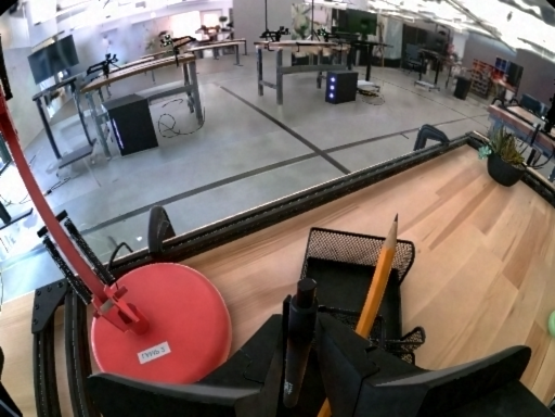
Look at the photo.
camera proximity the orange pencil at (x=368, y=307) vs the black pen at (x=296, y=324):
the black pen
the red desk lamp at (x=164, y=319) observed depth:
180 mm
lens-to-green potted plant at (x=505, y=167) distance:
341 mm
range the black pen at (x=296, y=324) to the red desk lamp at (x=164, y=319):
154 mm
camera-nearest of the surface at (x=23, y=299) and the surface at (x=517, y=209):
the surface at (x=23, y=299)
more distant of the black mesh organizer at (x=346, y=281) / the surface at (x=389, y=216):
the surface at (x=389, y=216)
